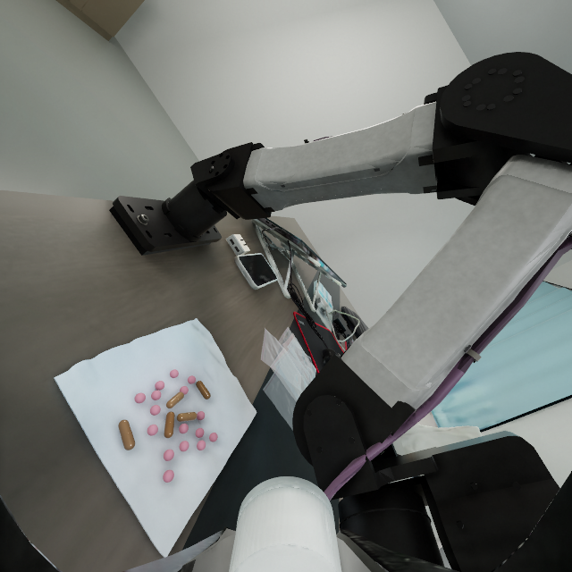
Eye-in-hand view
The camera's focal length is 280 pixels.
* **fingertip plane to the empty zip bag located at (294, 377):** 378mm.
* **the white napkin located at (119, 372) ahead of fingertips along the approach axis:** 135mm.
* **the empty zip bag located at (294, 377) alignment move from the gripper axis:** 15mm right, 125mm down.
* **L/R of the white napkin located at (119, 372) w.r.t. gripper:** Left.
